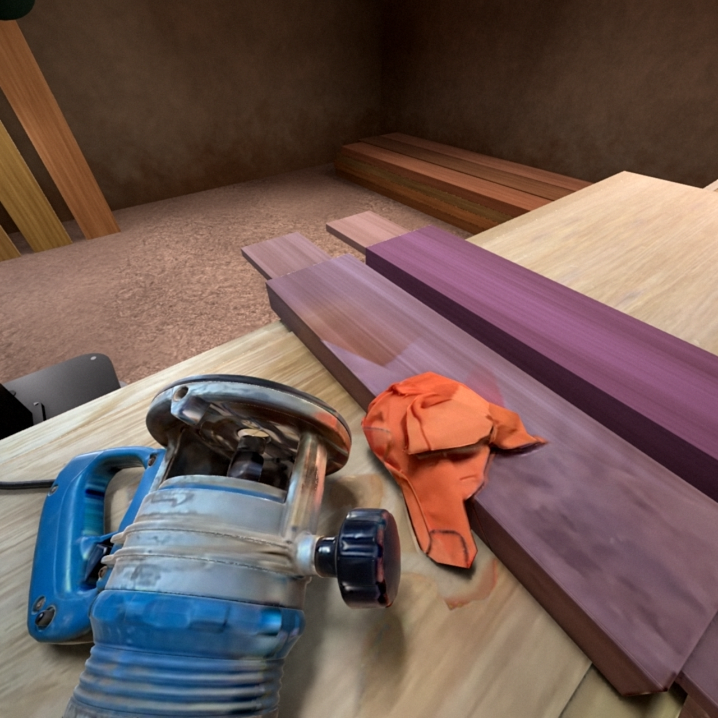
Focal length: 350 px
Input: Find the depth of the orange cloth at (418, 444). Use inches. Just the number.
Output: 9.9
Input: how far away is pixel (704, 379) from the camera in this shot
Use inches. Just the number.
Output: 13.0
Input: Can you tell how much farther the camera is from pixel (643, 418) than from pixel (216, 604)? Use inches. Just the number.
Output: 5.9
